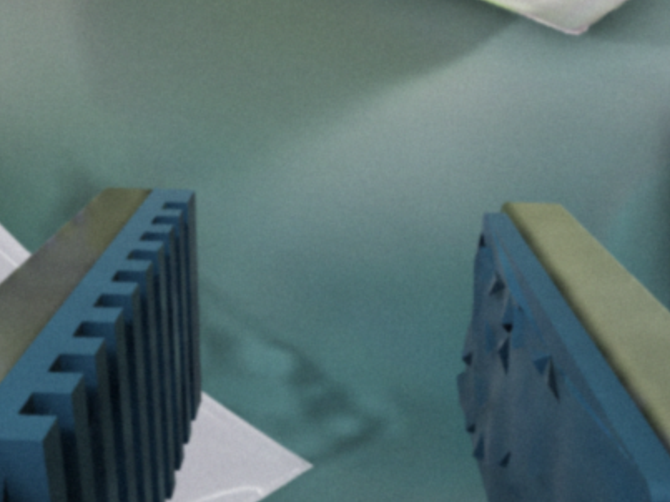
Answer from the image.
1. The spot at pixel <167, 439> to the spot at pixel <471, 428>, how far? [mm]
29mm
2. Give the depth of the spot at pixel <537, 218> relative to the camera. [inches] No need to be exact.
3in
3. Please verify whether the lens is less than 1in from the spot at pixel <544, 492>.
No
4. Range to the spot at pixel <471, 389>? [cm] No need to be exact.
7cm
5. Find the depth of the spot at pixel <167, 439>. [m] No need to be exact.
0.06m
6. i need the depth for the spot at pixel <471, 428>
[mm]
72mm
